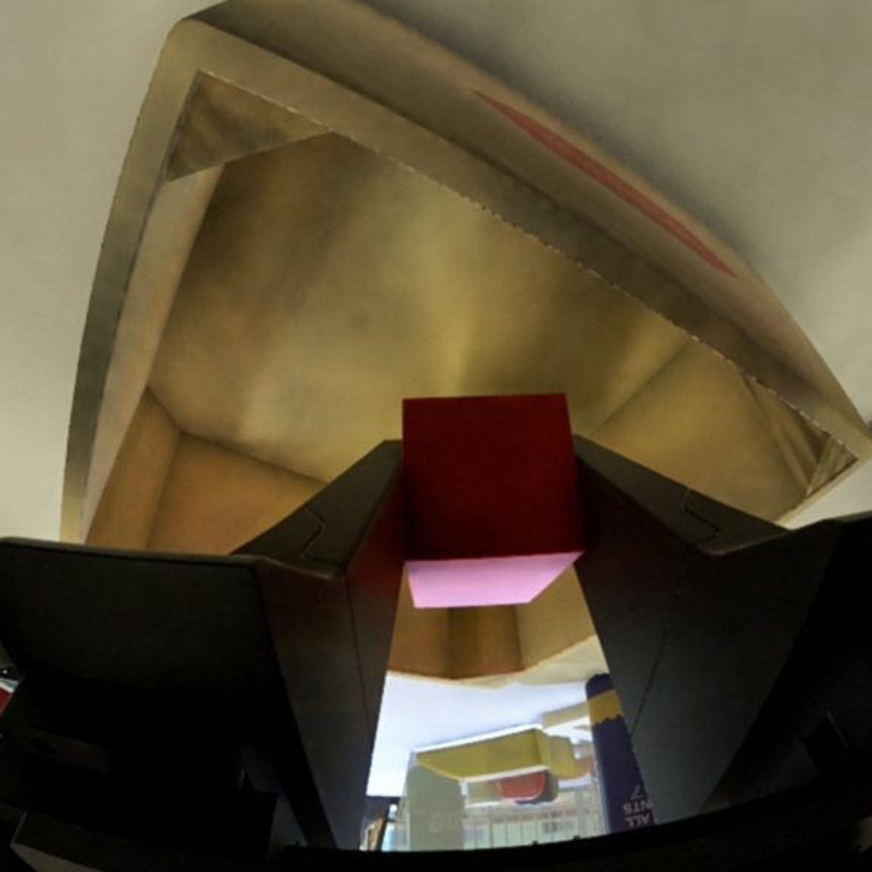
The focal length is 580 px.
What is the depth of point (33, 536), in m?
0.219
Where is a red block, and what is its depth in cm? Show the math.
Pixel: (482, 465)
Endpoints: (403, 503), (580, 497)
Size in pixels = √((580 − 403)² + (503 − 497)²) = 177 px
Real size ≈ 2.9 cm
Distance = focal length × real size / size in pixels = 580 × 2.9 / 177 = 9.5 cm
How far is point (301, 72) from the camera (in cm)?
4.7
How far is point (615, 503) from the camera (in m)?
0.079
